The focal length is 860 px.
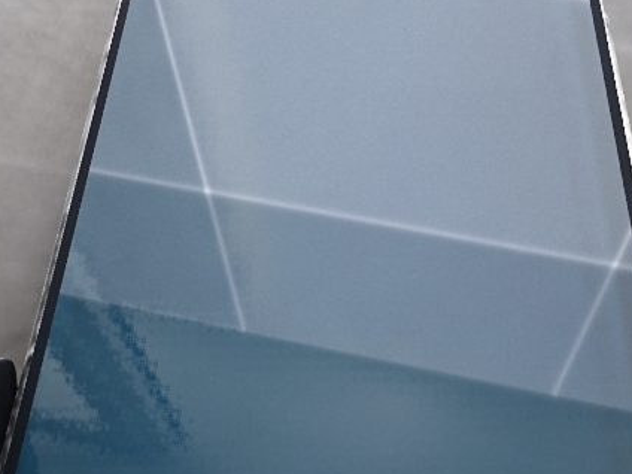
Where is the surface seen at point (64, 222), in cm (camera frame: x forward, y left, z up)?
(10.9, 3.2, 0.2)

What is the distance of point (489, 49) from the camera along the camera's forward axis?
122 mm

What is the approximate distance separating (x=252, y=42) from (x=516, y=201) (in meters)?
0.045

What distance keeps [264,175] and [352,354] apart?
28 mm

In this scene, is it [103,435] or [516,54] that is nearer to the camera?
[103,435]

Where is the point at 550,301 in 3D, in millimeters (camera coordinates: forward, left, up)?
(100, -28, -8)

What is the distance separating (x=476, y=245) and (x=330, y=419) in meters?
0.028

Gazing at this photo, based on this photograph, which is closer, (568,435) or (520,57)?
(568,435)

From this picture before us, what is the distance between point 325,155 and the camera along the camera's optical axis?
113mm

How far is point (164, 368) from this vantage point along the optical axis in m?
0.098

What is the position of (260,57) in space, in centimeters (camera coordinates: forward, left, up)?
(12.3, 0.8, 2.6)

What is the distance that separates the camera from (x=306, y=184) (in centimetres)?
11.1

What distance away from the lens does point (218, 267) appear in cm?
10.4

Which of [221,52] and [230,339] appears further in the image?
[221,52]

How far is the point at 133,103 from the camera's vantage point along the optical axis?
119 mm

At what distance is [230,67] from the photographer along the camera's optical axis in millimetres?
122

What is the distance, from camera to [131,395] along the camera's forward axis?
0.316 feet

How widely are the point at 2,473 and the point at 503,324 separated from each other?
0.057m

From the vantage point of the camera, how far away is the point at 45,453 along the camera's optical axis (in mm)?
93
